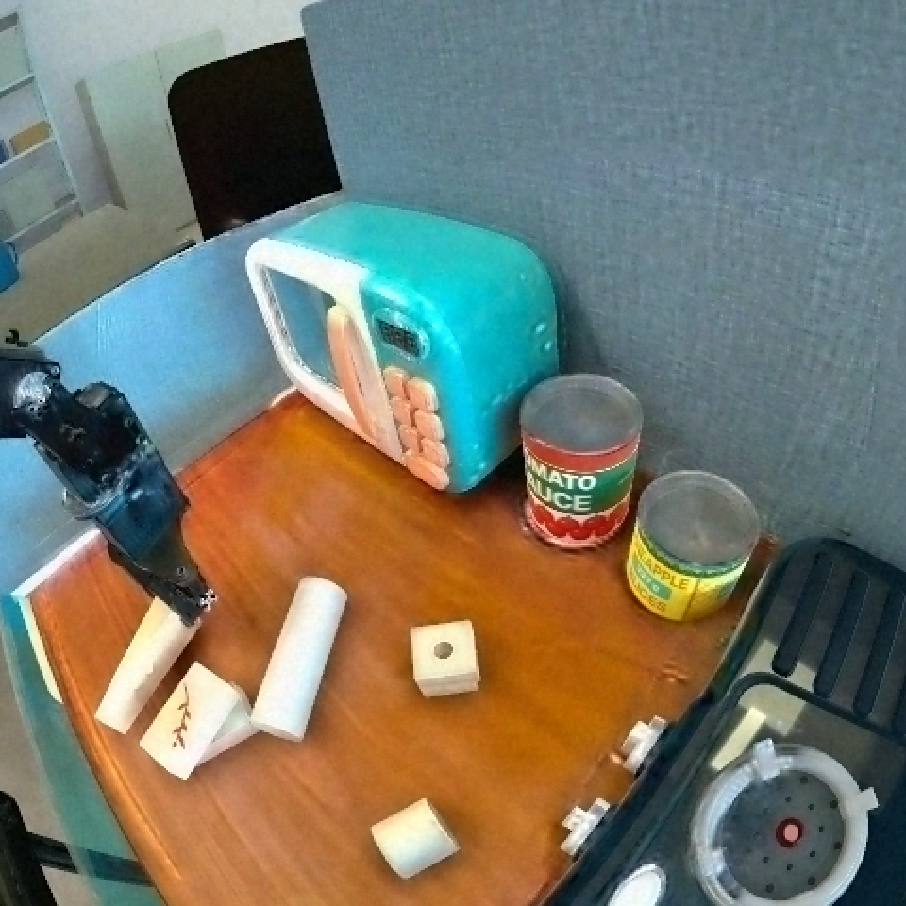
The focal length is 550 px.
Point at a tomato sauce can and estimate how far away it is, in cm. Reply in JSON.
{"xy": [574, 446], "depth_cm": 29.7}
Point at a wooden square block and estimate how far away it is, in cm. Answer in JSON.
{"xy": [463, 635], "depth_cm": 26.7}
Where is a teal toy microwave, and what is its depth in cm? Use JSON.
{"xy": [418, 285], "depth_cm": 27.2}
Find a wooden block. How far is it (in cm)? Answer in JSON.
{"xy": [212, 703], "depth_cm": 24.5}
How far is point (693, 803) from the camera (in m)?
0.19
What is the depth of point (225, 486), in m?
0.40
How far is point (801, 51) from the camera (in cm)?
15.2
